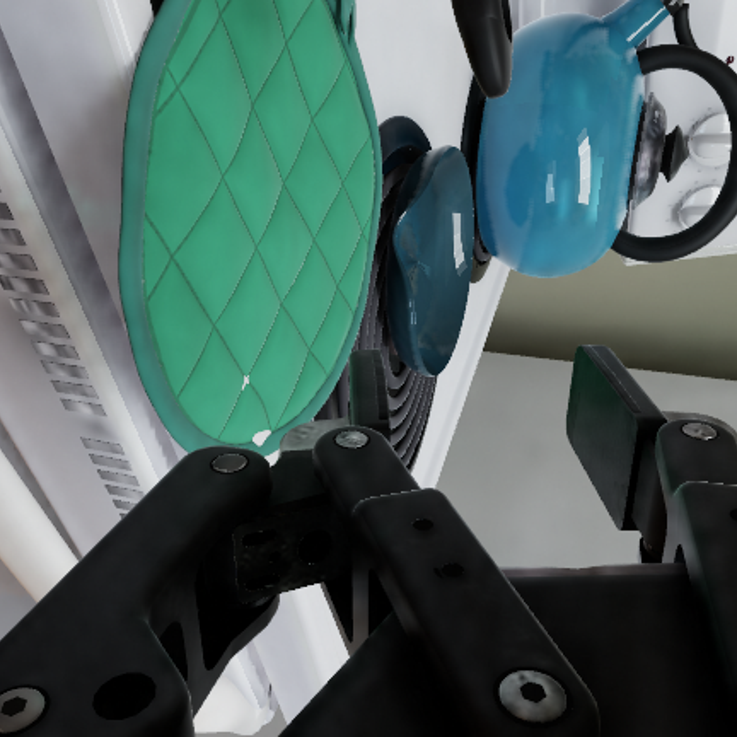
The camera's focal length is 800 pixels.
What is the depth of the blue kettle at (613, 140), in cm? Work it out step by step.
Actual size ≈ 18.0 cm
Opposite edges: (597, 17), (630, 258)
Size in pixels = √((630 − 597)² + (258 − 17)²) = 243 px
Distance = focal length × actual size / size in pixels = 800 × 18.0 / 243 = 59.3 cm
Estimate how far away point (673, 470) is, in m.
0.115
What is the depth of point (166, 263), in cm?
23.7
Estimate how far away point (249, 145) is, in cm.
27.3
